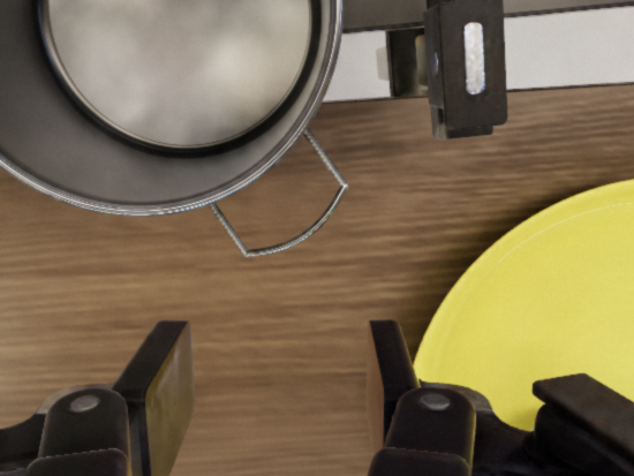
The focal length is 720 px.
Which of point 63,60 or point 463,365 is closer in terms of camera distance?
point 63,60

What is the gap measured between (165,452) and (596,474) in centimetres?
7.5

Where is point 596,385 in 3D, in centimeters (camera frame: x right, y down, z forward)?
(4.2, 2.2, 10.7)

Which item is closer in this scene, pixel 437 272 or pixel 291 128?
pixel 291 128

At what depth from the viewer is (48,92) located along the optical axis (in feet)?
0.709

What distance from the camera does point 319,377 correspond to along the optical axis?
0.943 feet

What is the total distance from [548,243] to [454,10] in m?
0.119

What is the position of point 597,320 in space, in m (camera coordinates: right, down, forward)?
(0.108, 0.032, 0.276)

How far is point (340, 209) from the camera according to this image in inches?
10.69

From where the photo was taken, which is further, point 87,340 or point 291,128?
point 87,340

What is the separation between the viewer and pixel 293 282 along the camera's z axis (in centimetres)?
27.8

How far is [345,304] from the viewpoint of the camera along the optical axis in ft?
0.920

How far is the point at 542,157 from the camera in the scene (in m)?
0.267

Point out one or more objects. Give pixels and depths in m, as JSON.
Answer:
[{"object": "steel pot", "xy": [125, 92], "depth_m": 0.229}]

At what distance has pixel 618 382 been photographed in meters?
0.282

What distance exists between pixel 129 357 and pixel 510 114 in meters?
0.173

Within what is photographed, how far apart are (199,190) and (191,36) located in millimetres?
73

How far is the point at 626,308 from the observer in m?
0.275
